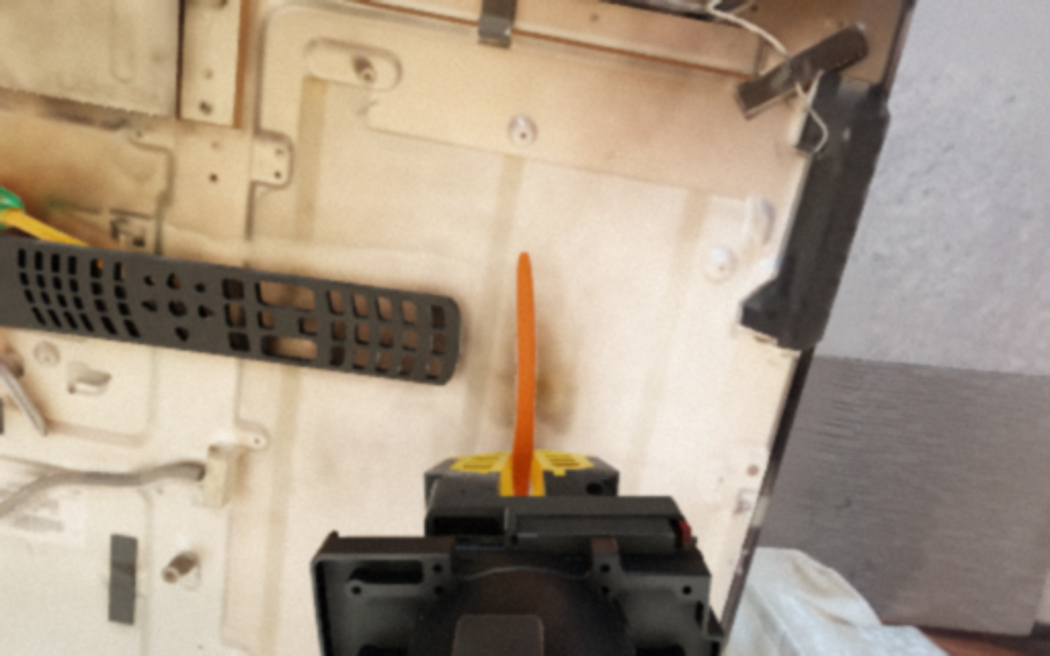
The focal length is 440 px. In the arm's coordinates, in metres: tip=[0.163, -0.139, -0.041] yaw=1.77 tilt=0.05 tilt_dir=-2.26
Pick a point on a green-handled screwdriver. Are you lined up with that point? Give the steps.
Green-handled screwdriver: pixel (23, 222)
Going straight down, the gripper lands at: (525, 430)
Gap right in the image: about -0.253 m
Gap up in the image: about 0.115 m
Image right, in the arm's axes = (cos(yaw), sin(yaw)) = (cos(1.77), sin(1.77)) = (-0.198, 0.980)
Image up, in the arm's axes = (-sin(yaw), cos(yaw)) = (-0.980, -0.198)
Move = gap right * image right + gap up * image up = -0.253 * (-0.198, 0.980) + 0.115 * (-0.980, -0.198) = (-0.063, -0.271) m
New position = tip + move = (0.163, -0.139) + (-0.063, -0.271) = (0.100, -0.410) m
Distance to move = sqrt((-0.063)^2 + (-0.271)^2) = 0.278 m
Lined up (within 0.02 m)? 0.278 >= 0.02, so no
